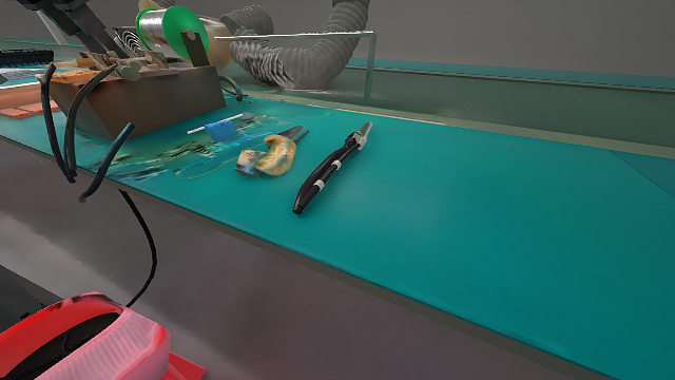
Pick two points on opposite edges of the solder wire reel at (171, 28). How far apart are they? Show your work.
True span ≈ 7.6 cm
Endpoints: (171, 6), (171, 58)
Span in pixels = 58 - 6 = 52 px
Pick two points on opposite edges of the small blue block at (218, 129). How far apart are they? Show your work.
True span ≈ 3.5 cm
Endpoints: (208, 134), (233, 124)
Span in pixels = sqrt((233 - 208)^2 + (134 - 124)^2) = 27 px
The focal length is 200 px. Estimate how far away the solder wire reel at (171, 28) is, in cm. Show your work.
Distance from the camera = focal length * true span / span in pixels = 200 * 7.6 / 52 = 29.2 cm
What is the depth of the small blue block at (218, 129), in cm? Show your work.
Distance from the camera = focal length * true span / span in pixels = 200 * 3.5 / 27 = 25.9 cm
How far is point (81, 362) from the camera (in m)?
0.232
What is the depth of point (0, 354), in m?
0.251
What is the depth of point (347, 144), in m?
0.237
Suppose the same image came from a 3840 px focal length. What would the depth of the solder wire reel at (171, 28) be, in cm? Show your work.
Distance from the camera = focal length * true span / span in pixels = 3840 * 7.6 / 52 = 561.2 cm
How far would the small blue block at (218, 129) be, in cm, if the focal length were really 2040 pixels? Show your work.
Distance from the camera = focal length * true span / span in pixels = 2040 * 3.5 / 27 = 264.4 cm
